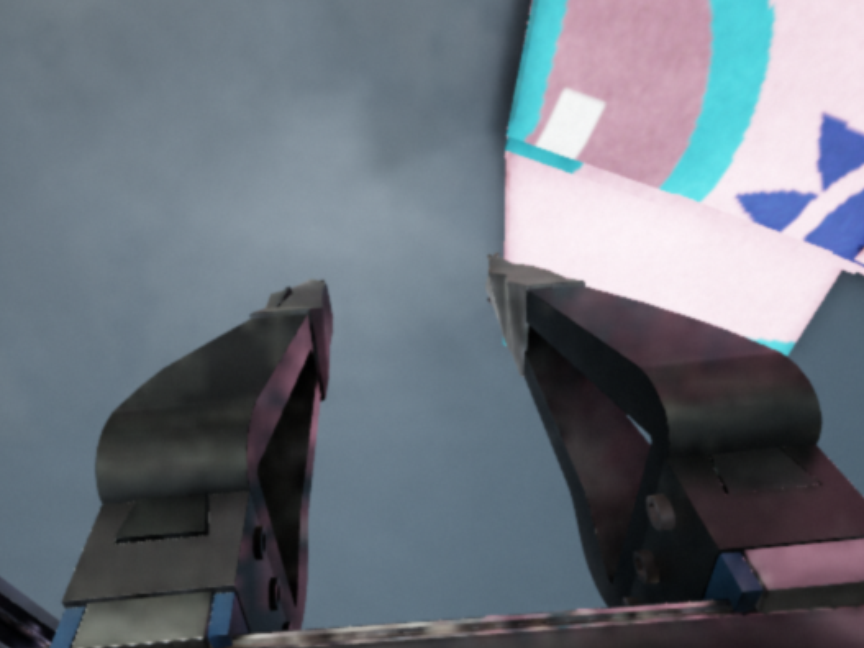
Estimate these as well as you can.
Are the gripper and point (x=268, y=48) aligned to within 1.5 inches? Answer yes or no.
no
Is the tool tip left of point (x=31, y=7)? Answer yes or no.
no
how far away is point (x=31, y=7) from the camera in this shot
6.8 inches
